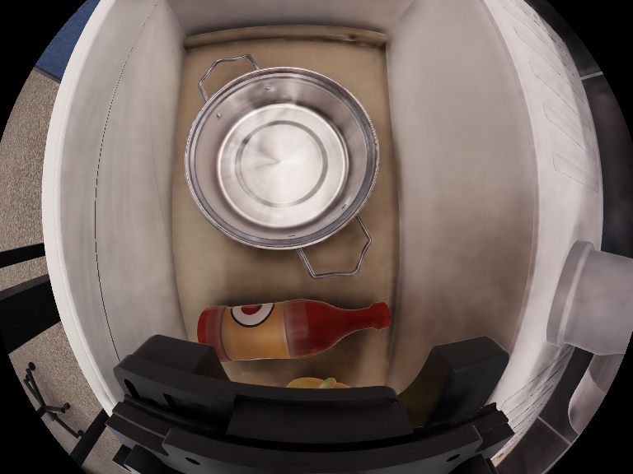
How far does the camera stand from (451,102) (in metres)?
0.077

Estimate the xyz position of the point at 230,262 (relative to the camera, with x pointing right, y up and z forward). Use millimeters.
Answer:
(-51, -15, 129)

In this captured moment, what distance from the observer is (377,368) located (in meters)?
0.152

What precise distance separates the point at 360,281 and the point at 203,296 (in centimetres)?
10.0

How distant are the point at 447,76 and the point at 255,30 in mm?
122

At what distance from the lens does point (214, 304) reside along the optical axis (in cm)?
12.9

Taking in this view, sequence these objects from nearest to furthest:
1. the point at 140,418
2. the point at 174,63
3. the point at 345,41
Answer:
1. the point at 140,418
2. the point at 174,63
3. the point at 345,41

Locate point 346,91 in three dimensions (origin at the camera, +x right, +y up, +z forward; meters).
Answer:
(0.016, 0.077, 0.102)

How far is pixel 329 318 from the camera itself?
111mm

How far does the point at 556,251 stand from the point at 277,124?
0.153 m

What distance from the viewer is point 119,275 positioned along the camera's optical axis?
2.78 inches

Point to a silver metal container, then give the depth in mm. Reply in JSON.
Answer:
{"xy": [286, 192], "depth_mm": 129}

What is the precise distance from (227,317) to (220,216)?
5.2 centimetres

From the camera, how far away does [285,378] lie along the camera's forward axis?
142mm

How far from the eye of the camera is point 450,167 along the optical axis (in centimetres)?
8.7

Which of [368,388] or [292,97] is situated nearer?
[368,388]

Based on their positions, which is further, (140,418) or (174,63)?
(174,63)

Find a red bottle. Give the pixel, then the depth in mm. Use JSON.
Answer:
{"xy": [224, 332], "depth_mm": 102}

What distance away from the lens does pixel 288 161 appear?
12.8 cm
